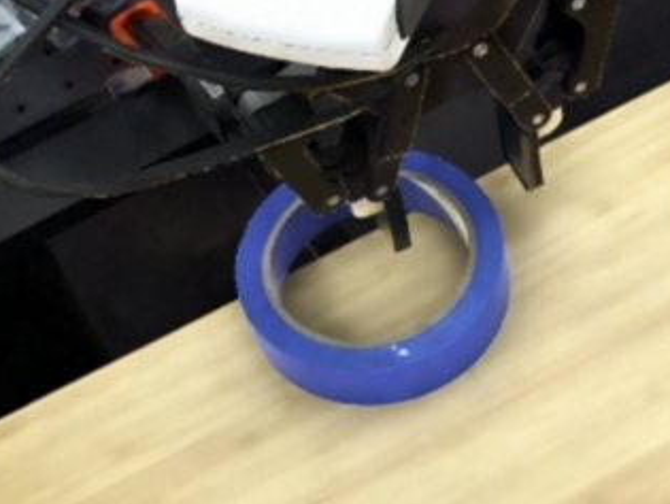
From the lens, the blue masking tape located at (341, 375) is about 27.2 inches away.
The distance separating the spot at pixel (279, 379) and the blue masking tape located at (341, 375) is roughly 1.5 inches.
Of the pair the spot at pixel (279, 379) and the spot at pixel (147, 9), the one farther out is the spot at pixel (147, 9).
